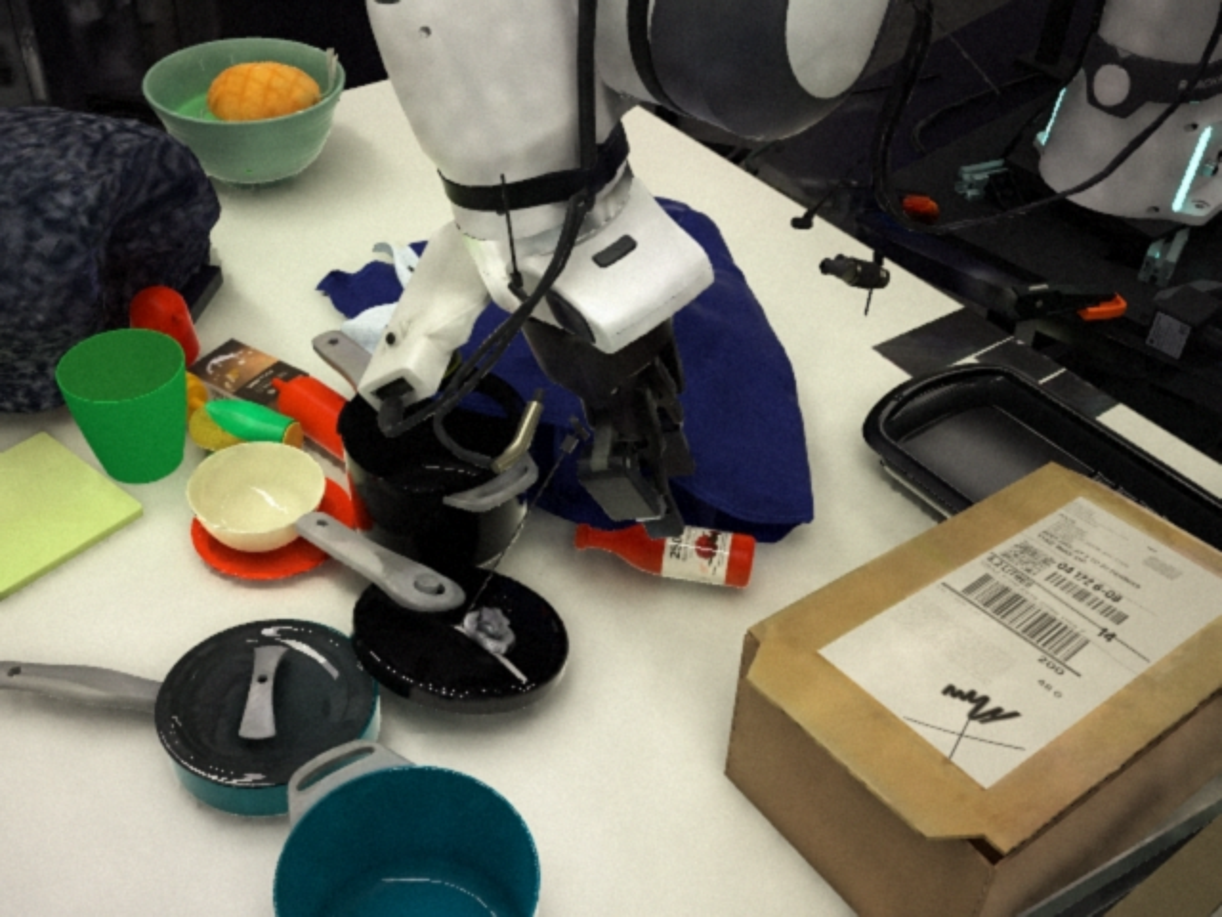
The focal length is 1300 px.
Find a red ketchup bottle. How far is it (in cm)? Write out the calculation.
Pixel: (711, 547)
Endpoints: (574, 535), (751, 562)
Apparent size = √((751 - 574)² + (562 - 535)²) = 179 px
Real size ≈ 10.9 cm
Depth = focal length × real size / apparent size = 1300 × 10.9 / 179 = 79.2 cm
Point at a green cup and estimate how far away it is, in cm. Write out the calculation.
Pixel: (146, 442)
Endpoints: (121, 328), (121, 480)
Apparent size = 480 - 328 = 152 px
Real size ≈ 9.8 cm
Depth = focal length × real size / apparent size = 1300 × 9.8 / 152 = 83.8 cm
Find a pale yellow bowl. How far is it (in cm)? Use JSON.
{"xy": [258, 511], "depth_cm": 82.7}
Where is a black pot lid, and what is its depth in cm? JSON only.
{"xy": [394, 621], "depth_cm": 71.4}
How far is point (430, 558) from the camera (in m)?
0.78
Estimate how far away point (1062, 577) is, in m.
0.66
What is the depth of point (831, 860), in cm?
63.8
